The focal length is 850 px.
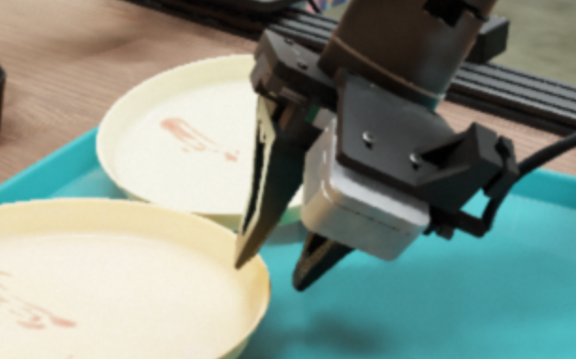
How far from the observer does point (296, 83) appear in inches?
13.42

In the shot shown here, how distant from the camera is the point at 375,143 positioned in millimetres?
303

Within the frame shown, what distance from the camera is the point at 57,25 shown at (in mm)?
809

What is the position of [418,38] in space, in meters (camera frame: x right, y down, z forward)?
(0.054, -0.058, 0.345)

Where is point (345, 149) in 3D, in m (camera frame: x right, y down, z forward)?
(0.020, -0.010, 0.293)

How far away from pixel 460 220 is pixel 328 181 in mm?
59

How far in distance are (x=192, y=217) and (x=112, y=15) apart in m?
0.424

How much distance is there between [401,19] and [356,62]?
0.026m

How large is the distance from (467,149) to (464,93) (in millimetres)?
377

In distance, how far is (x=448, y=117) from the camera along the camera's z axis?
0.644 m

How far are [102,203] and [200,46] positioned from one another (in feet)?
1.042

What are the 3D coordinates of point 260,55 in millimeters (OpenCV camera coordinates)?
(-12, -55, 379)

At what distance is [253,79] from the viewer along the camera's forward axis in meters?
0.372

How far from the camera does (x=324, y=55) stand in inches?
14.55

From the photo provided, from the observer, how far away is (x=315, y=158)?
314 millimetres

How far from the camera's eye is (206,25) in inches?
32.04

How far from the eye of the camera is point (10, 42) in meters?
0.768
